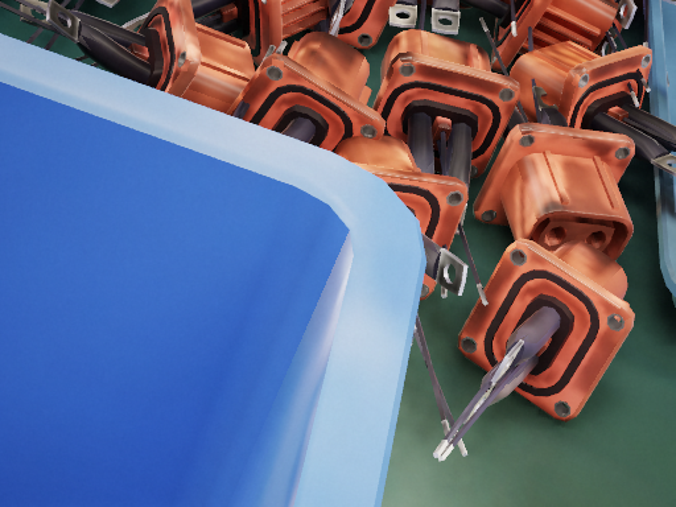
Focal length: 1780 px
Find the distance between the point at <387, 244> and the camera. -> 241 millimeters
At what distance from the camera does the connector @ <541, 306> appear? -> 461 millimeters
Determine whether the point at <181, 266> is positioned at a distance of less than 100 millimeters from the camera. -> No
